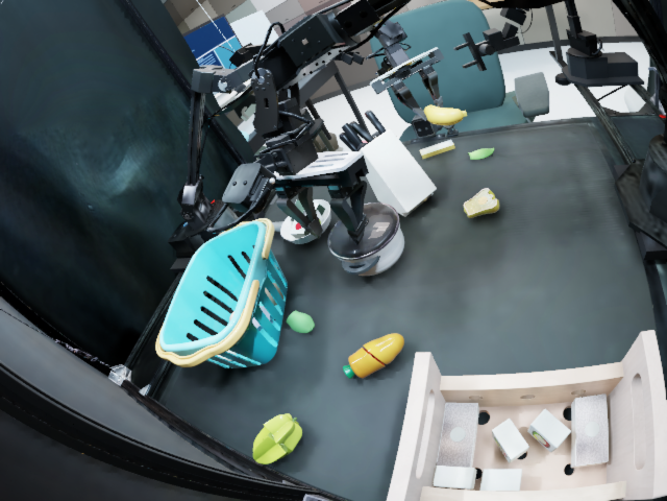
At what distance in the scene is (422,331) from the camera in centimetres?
40.2

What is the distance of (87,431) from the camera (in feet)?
0.40

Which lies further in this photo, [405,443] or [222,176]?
[222,176]

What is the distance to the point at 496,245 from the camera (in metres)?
0.43

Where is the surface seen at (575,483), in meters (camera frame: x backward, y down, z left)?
(-0.183, 0.221, -0.229)

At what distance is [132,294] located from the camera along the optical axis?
0.72 m

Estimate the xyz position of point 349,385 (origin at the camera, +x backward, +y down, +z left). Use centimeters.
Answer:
(-39.7, 17.8, -2.1)

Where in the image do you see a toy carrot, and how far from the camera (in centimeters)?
(367, 364), 37.3 centimeters

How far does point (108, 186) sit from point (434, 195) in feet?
2.71

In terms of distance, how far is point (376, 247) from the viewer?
0.46 m

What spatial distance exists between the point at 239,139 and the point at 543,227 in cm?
102.0

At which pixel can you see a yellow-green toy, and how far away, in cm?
[286,434], 34.0 cm

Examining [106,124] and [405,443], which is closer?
[405,443]

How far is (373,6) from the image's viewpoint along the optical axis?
9.11 inches

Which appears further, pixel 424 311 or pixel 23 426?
pixel 424 311

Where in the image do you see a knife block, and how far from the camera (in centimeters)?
(399, 190), 53.3 centimeters

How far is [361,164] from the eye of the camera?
0.34 m

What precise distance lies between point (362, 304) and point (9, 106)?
0.88 metres

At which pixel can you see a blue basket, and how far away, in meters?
[226, 243], 0.573 meters

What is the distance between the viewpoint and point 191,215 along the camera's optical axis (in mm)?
667

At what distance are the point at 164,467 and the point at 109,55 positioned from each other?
94.3 cm
